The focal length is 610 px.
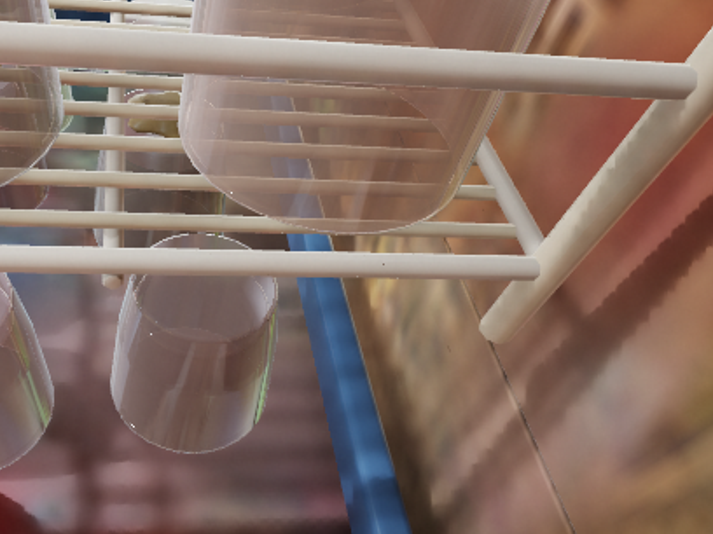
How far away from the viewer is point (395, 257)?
139mm

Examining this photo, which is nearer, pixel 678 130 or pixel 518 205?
pixel 678 130

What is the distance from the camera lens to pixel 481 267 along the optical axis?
0.146 m

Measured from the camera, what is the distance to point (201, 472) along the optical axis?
0.216 metres

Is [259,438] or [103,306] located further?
[103,306]

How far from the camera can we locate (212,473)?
21.7cm

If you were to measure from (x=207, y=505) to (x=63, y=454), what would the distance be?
0.058 metres

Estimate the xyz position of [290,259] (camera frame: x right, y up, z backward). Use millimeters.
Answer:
(-15, 1, -130)

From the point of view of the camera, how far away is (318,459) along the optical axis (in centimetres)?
23.7

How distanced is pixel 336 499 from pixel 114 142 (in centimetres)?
15.3

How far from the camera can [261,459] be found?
0.749ft

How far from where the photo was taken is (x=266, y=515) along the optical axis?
21.3 cm

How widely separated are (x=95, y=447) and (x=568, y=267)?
0.166 meters

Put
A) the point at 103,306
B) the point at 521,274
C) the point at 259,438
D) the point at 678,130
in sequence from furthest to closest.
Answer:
the point at 103,306 → the point at 259,438 → the point at 521,274 → the point at 678,130

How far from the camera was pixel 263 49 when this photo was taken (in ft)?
0.312

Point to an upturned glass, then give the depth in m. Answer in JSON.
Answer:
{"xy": [170, 372], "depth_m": 0.191}

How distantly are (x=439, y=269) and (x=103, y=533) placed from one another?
144mm

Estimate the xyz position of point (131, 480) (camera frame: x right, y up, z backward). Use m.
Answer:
(-0.082, -0.079, -0.204)
